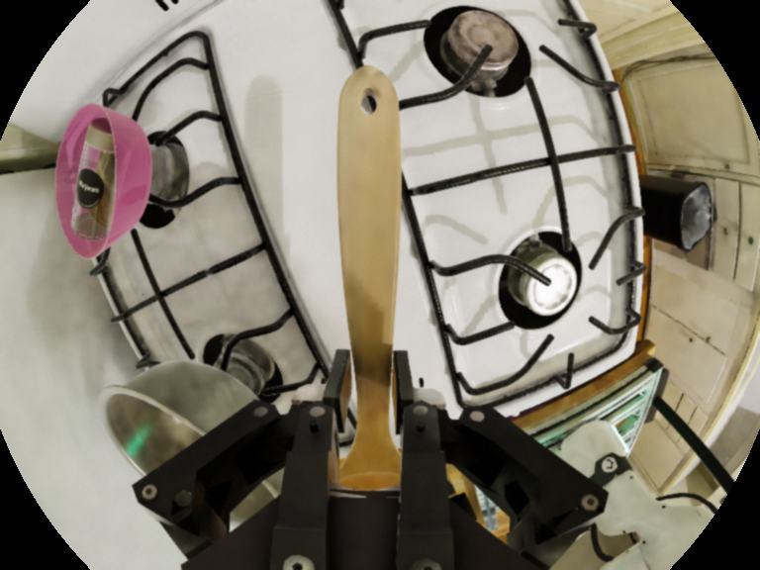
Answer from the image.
1. What planar move lines the claw up with the burner grate at (523, 165), no forward motion?
10.4 centimeters right, 10.4 centimeters up
2. After going 11 centimeters forward, am I still short of the burner grate at (523, 165)?
No
